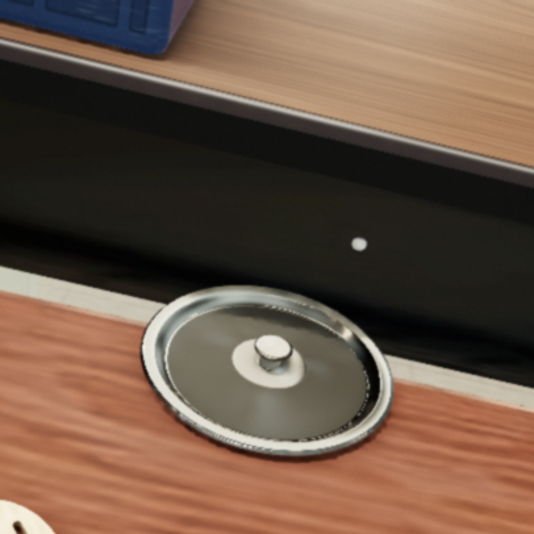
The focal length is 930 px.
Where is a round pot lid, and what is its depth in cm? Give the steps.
Location: (199, 354)
Endpoints: (142, 339), (391, 401)
Span in the image = sqrt((391 - 142)^2 + (401 - 339)^2) = 257 px
Physical span ≈ 9.7 cm
Depth = focal length * physical span / span in the image = 930 * 9.7 / 257 = 35.1 cm
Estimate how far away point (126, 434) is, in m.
0.316
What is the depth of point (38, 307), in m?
0.360
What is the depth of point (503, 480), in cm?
34.1
